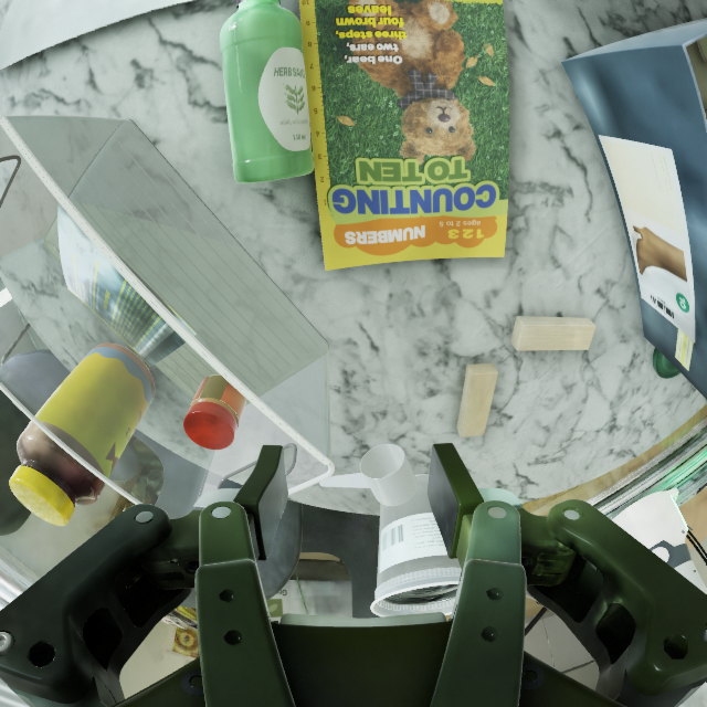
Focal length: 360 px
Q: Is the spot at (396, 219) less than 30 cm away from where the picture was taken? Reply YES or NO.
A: YES
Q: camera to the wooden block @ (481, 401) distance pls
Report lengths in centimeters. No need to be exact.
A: Roughly 31 cm
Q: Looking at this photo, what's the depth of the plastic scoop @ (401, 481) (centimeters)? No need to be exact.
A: Roughly 33 cm
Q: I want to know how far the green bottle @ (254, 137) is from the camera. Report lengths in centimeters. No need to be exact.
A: Roughly 17 cm
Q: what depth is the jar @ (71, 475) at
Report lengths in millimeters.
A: Roughly 189 mm
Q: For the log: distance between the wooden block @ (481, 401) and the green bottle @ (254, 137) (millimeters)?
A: Roughly 269 mm
